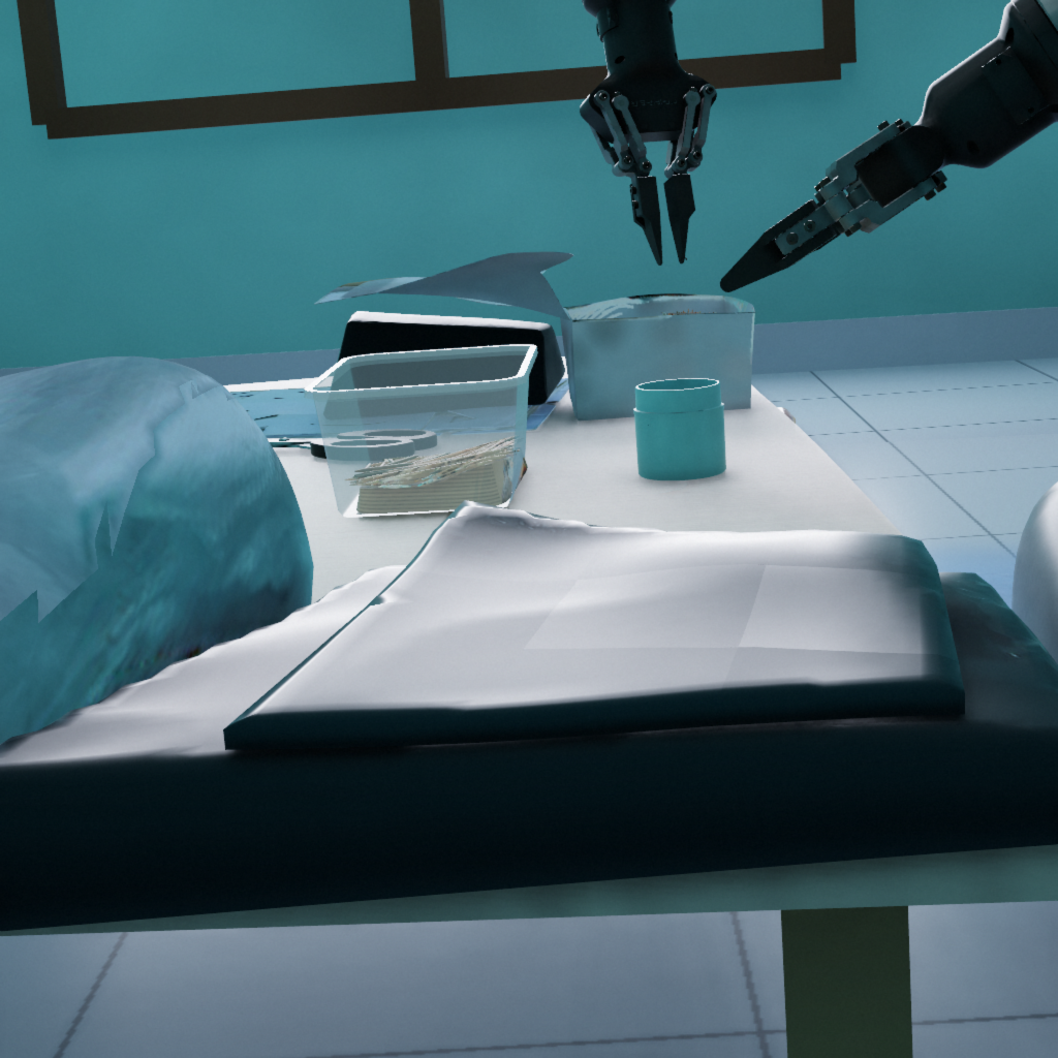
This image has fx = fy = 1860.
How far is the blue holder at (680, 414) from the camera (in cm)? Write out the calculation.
Actual size ~ 5.1 cm
Edges: (635, 431), (724, 427)
Apparent size = sqrt((724 - 635)**2 + (431 - 427)**2) = 89 px
Depth = focal length * actual size / apparent size = 1860 * 5.1 / 89 = 106.6 cm
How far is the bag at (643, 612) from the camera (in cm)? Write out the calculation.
Actual size ~ 19.8 cm
Edges: (339, 628), (944, 598)
Apparent size = sqrt((944 - 339)**2 + (628 - 598)**2) = 606 px
Depth = focal length * actual size / apparent size = 1860 * 19.8 / 606 = 60.8 cm
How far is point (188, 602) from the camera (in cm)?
63.8
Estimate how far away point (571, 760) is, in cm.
51.2
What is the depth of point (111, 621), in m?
0.599
